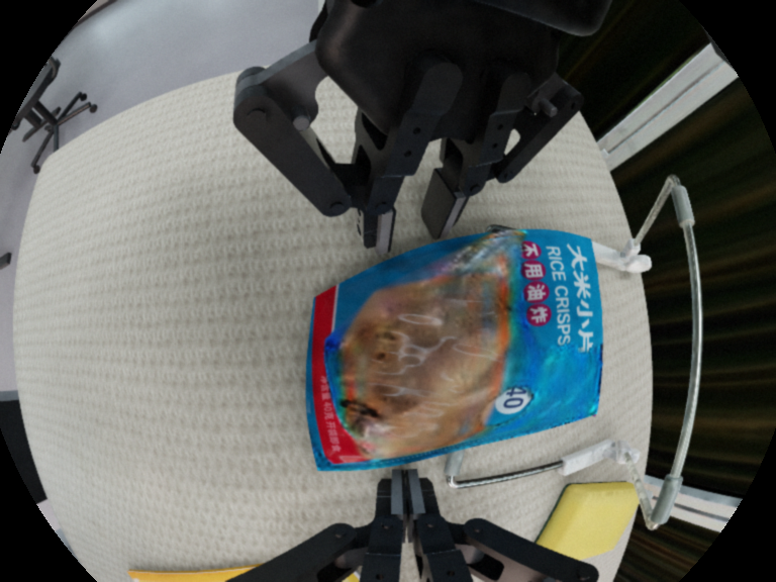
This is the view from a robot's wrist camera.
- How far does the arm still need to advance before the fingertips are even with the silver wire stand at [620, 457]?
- 0.005 meters
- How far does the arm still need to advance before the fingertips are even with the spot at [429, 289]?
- 0.012 meters
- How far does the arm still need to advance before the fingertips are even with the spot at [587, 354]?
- 0.022 meters
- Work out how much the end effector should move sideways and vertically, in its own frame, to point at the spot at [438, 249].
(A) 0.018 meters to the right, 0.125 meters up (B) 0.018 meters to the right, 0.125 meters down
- A
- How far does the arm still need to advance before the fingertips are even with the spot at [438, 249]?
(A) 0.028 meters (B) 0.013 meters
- A
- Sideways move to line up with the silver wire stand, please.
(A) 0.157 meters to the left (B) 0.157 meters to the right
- B
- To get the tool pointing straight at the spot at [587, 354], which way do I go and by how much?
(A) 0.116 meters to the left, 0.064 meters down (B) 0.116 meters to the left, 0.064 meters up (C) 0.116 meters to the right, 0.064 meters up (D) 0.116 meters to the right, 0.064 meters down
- C
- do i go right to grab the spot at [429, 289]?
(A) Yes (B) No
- A
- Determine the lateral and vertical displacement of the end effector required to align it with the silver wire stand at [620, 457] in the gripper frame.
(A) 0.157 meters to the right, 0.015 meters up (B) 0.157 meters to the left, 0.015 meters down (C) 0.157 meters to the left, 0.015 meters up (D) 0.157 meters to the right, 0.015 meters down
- D
